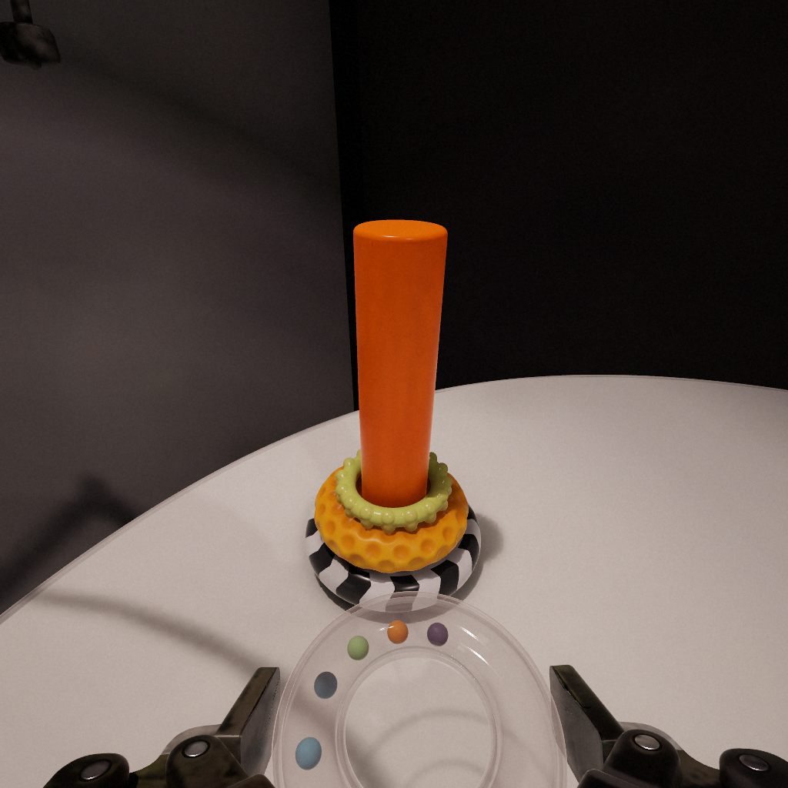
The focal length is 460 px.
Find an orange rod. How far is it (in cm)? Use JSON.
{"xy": [383, 281], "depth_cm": 18.6}
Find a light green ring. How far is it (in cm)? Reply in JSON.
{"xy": [393, 519], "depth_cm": 23.2}
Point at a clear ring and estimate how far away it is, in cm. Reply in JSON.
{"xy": [465, 638], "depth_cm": 14.7}
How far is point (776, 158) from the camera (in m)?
0.781
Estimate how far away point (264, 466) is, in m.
0.363
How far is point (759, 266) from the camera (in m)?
0.843
